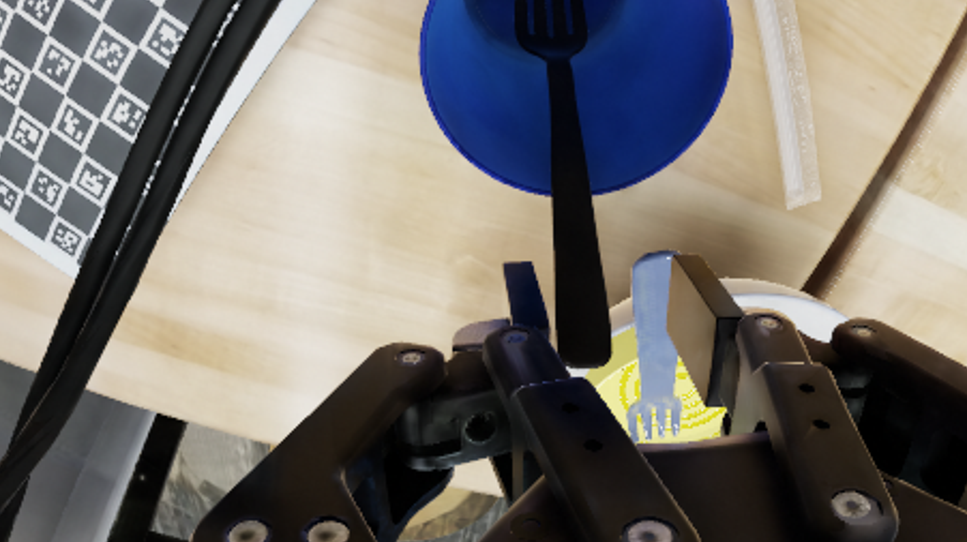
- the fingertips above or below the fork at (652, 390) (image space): above
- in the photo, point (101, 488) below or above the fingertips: below
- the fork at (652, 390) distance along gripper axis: 9 cm
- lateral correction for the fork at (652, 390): right
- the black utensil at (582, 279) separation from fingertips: 1 cm
